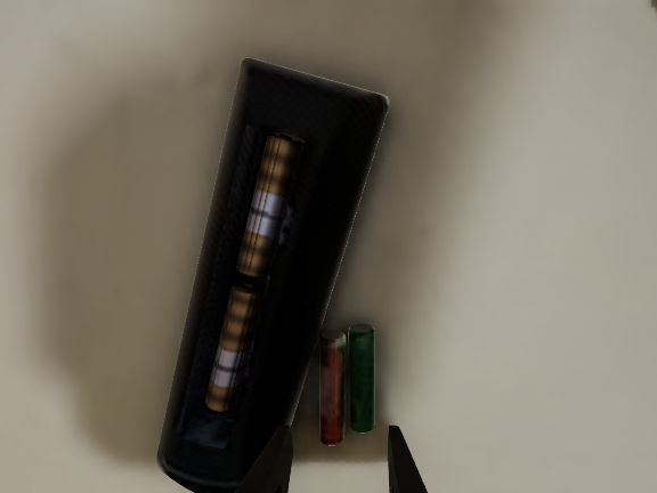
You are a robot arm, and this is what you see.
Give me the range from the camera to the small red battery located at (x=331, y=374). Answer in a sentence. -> The small red battery located at (x=331, y=374) sits about 118 millimeters away.
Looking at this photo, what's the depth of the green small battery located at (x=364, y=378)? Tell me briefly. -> Around 117 millimeters.
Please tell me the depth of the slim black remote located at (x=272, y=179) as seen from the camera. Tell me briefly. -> 103 millimeters, roughly.
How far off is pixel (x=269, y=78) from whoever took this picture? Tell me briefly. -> Around 97 millimeters.
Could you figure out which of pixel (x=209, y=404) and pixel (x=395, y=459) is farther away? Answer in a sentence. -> Pixel (x=209, y=404) is further away.
